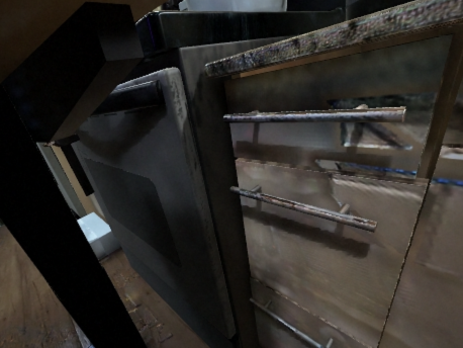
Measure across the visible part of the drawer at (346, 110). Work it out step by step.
Real span ≈ 12.5 cm
Edges: (335, 57), (359, 172)
Apparent span = √((359 − 335)² + (172 − 57)²) = 117 px
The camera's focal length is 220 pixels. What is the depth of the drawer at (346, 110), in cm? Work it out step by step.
Depth = focal length × real span / apparent span = 220 × 12.5 / 117 = 23.5 cm
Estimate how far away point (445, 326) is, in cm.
26.2
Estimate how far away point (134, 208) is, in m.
0.627
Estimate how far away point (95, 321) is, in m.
0.262
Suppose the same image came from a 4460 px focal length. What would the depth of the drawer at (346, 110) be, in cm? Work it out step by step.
Depth = focal length × real span / apparent span = 4460 × 12.5 / 117 = 476.5 cm
